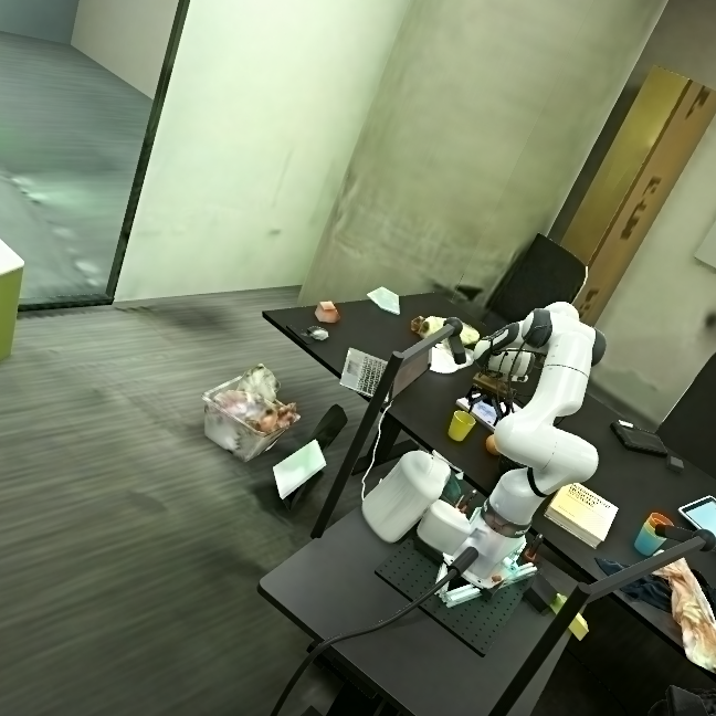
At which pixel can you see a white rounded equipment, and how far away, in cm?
(392, 516), 191.4 cm

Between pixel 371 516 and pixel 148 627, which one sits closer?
pixel 371 516

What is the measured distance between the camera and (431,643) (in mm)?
1684

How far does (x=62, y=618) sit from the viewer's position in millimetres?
2328

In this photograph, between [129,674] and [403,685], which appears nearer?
[403,685]

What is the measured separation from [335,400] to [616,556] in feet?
6.394

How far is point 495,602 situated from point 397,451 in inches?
76.47

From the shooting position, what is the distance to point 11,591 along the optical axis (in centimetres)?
234.1

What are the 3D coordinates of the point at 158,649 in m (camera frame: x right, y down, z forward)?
(-0.614, 0.895, 2.362)

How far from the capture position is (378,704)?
1728 millimetres

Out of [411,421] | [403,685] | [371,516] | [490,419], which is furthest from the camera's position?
[490,419]

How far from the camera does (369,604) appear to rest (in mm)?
1710

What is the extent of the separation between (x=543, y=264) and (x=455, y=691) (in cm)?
308.4

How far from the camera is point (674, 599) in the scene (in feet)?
7.315

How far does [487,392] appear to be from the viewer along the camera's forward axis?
2532mm

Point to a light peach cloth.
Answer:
(707,634)

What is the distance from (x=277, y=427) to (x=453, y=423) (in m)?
0.939

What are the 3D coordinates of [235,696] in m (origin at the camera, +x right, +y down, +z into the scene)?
(-0.369, 1.021, 2.322)

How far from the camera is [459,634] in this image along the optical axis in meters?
1.727
